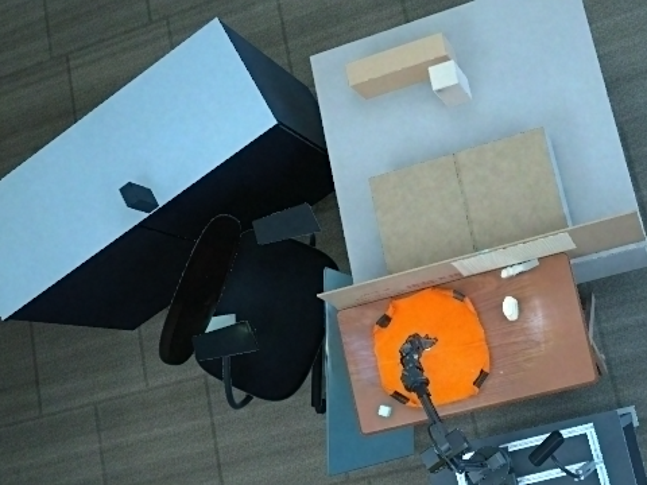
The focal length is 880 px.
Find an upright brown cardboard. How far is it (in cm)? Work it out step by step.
Pixel: (401, 282)
Endpoints: (330, 304), (641, 224)
Span in pixels = √((641 − 330)² + (304 − 224)²) = 321 px
Real span ≈ 84.6 cm
Depth = focal length × real span ÷ span in pixels = 880 × 84.6 ÷ 321 = 231.9 cm
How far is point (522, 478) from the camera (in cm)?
226.5
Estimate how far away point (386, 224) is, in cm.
241.0
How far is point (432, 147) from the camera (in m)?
2.553
